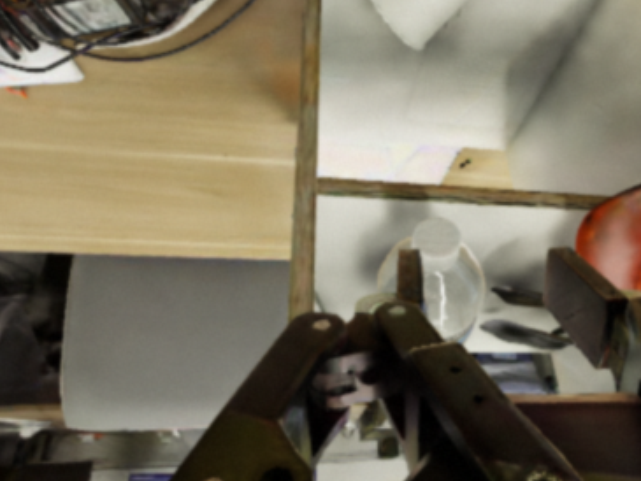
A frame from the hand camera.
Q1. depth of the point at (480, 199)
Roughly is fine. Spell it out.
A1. eleven inches

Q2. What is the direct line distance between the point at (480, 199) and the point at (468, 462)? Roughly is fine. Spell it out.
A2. nine inches

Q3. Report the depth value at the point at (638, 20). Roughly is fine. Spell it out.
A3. sixteen inches

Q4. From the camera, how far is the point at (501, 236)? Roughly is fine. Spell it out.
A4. twelve inches

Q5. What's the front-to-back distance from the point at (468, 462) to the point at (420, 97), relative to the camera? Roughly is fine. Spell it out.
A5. twenty-one inches

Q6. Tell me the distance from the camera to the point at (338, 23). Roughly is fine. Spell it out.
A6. twenty inches

